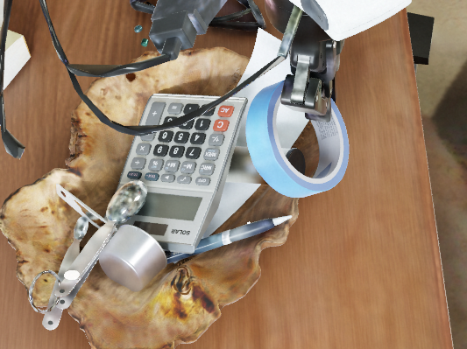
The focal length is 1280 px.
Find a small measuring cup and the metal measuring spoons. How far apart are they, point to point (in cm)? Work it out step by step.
Small measuring cup: at (139, 260), depth ≈ 103.8 cm
Metal measuring spoons: at (68, 285), depth ≈ 101.7 cm
Difference across the image ≈ 5.7 cm
Depth difference = 103.8 - 101.7 = 2.1 cm
Straight-line distance = √(difference across the image² + depth difference²) = √(5.7² + 2.1²) = 6.1 cm
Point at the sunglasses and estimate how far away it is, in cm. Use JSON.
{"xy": [258, 17], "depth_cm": 123.1}
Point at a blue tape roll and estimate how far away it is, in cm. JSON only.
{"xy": [296, 184], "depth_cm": 101.5}
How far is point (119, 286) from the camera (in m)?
1.063
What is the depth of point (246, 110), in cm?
115.3
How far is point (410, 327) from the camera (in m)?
1.054
